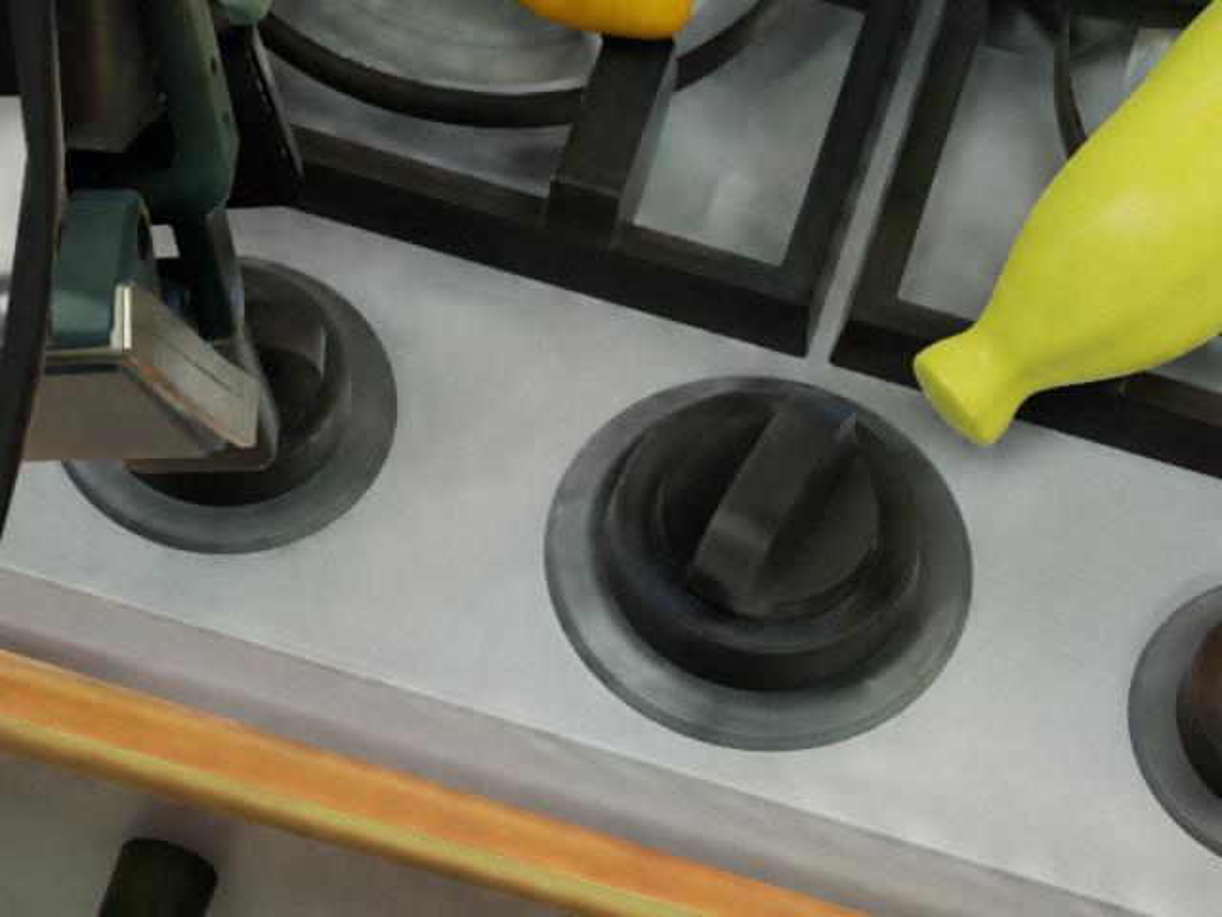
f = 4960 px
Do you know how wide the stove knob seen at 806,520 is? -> about 4.4 centimeters
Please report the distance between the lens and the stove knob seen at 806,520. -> about 68.6 centimeters
